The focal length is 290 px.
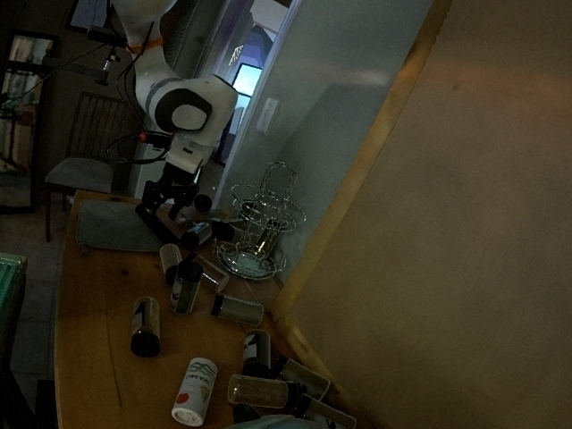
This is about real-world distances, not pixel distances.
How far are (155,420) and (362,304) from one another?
328 mm

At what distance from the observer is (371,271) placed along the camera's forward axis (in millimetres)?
406

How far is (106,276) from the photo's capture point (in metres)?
0.456

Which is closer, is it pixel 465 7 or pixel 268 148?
pixel 465 7

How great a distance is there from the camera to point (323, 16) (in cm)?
71.1

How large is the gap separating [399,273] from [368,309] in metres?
0.070

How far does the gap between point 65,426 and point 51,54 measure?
2203mm

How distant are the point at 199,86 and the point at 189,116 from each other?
6.1cm

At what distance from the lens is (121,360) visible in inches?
12.81

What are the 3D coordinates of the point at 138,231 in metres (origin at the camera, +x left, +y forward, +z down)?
(0.344, 0.622, 0.039)

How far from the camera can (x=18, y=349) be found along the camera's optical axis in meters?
0.820

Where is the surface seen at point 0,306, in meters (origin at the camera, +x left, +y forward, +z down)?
(0.540, 0.340, 0.173)

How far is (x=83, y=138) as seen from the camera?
1901 mm

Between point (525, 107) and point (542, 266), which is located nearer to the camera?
point (542, 266)

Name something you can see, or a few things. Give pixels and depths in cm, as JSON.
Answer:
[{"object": "wire basket", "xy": [251, 266], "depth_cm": 69.1}, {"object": "grey quilted mat", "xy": [109, 227], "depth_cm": 57.7}, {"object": "white printed container", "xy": [191, 410], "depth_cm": 27.4}, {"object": "chair", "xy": [77, 174], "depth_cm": 150.2}, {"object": "spice jar", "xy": [244, 390], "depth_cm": 33.5}]

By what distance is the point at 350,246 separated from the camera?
1.457 ft

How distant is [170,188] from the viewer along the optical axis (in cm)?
60.0

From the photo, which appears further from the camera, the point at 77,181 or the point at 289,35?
the point at 77,181
